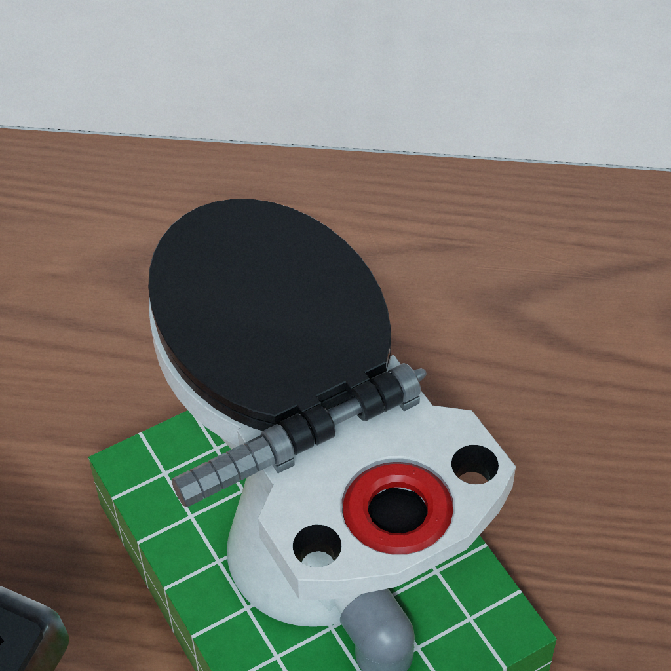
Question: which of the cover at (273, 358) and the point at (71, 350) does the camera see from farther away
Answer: point at (71, 350)

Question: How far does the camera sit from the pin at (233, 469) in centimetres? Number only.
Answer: 51.1

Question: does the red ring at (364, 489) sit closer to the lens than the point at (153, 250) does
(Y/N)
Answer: Y

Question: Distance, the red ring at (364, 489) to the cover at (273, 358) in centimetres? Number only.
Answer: 5.9

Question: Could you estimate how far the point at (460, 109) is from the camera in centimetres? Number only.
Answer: 82.3

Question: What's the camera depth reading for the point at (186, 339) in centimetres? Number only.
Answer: 54.3

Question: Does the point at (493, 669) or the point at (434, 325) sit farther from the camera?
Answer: point at (434, 325)

